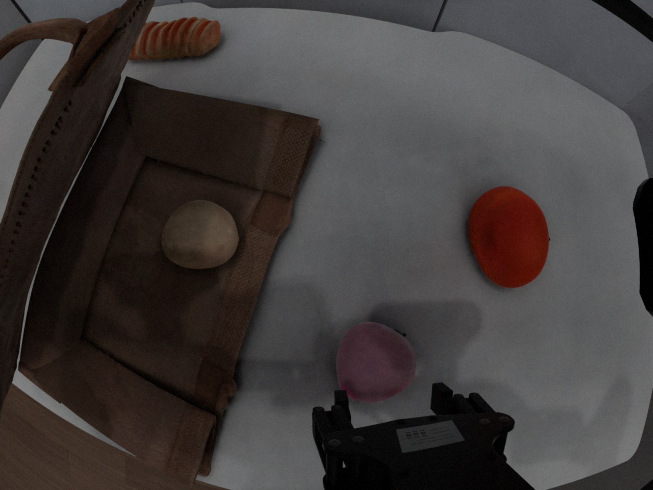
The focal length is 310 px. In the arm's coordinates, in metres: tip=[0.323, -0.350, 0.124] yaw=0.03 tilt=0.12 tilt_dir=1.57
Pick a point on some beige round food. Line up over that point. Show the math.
Beige round food: pixel (206, 235)
Where the gripper would land: (383, 392)
Offset right in the image ≈ -0.130 m
Offset up in the image ≈ 0.115 m
Image right, in the arm's axes = (cos(yaw), sin(yaw)) = (cos(0.03), sin(0.03)) = (1.000, 0.030)
Image up, in the arm's axes = (-sin(yaw), cos(yaw)) = (-0.030, 1.000)
Move = offset right × image right + offset up × image up = -0.130 × (1.000, 0.030) + 0.115 × (-0.030, 1.000) = (-0.133, 0.111) m
Goal = tip + move = (0.323, -0.350) + (-0.133, 0.111) = (0.190, -0.239) m
Distance to move = √((-0.133)² + 0.111²) = 0.173 m
Lined up before moving (within 0.02 m)? 0.173 ≥ 0.02, so no
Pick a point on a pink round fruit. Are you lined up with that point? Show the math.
Pink round fruit: pixel (378, 364)
Where the gripper would land: (383, 392)
Offset right in the image ≈ -0.004 m
Offset up in the image ≈ 0.022 m
Image right, in the arm's axes = (cos(yaw), sin(yaw)) = (cos(0.03), sin(0.03)) = (1.000, 0.030)
Image up, in the arm's axes = (-sin(yaw), cos(yaw)) = (-0.030, 1.000)
Move = offset right × image right + offset up × image up = -0.004 × (1.000, 0.030) + 0.022 × (-0.030, 1.000) = (-0.005, 0.022) m
Goal = tip + move = (0.323, -0.350) + (-0.005, 0.022) = (0.318, -0.328) m
Distance to move = √((-0.005)² + 0.022²) = 0.023 m
Lined up (within 0.02 m)? 0.023 ≥ 0.02, so no
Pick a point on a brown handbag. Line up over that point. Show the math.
Brown handbag: pixel (146, 357)
Where the gripper would land: (383, 392)
Offset right in the image ≈ -0.207 m
Offset up in the image ≈ 0.011 m
Image right, in the arm's axes = (cos(yaw), sin(yaw)) = (cos(0.03), sin(0.03)) = (1.000, 0.030)
Image up, in the arm's axes = (-sin(yaw), cos(yaw)) = (-0.030, 1.000)
Move = offset right × image right + offset up × image up = -0.207 × (1.000, 0.030) + 0.011 × (-0.030, 1.000) = (-0.207, 0.005) m
Goal = tip + move = (0.323, -0.350) + (-0.207, 0.005) = (0.116, -0.345) m
Distance to move = √((-0.207)² + 0.005²) = 0.207 m
Lined up before moving (within 0.02 m)? 0.207 ≥ 0.02, so no
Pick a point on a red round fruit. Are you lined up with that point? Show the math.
Red round fruit: pixel (507, 225)
Where the gripper would land: (383, 392)
Offset right in the image ≈ 0.117 m
Offset up in the image ≈ 0.126 m
Image right, in the arm's axes = (cos(yaw), sin(yaw)) = (cos(0.03), sin(0.03)) = (1.000, 0.030)
Image up, in the arm's axes = (-sin(yaw), cos(yaw)) = (-0.030, 1.000)
Move = offset right × image right + offset up × image up = 0.117 × (1.000, 0.030) + 0.126 × (-0.030, 1.000) = (0.113, 0.130) m
Goal = tip + move = (0.323, -0.350) + (0.113, 0.130) = (0.436, -0.220) m
Distance to move = √(0.113² + 0.130²) = 0.172 m
Lined up (within 0.02 m)? 0.172 ≥ 0.02, so no
